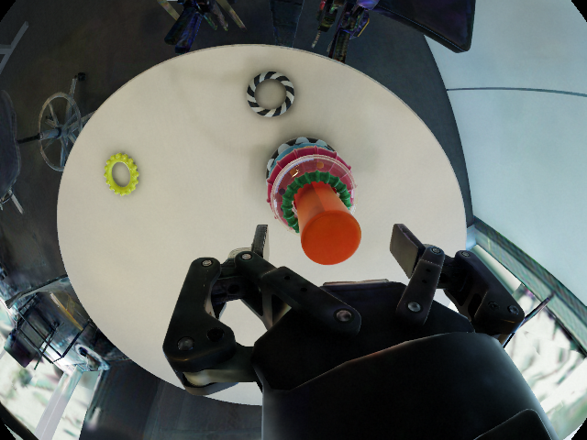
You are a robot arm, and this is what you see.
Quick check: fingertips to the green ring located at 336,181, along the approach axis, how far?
0.042 m
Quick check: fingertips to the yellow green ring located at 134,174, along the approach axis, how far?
0.158 m
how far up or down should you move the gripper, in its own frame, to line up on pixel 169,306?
down by 0.257 m
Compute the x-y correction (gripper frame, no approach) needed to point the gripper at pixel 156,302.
left by 0.301 m and down by 0.247 m
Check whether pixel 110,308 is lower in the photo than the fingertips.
yes
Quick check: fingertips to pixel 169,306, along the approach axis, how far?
0.174 m
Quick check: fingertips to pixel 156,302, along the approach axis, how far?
0.174 m
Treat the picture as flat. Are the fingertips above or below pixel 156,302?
above
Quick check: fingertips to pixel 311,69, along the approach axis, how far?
0.172 m
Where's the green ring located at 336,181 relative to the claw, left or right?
right
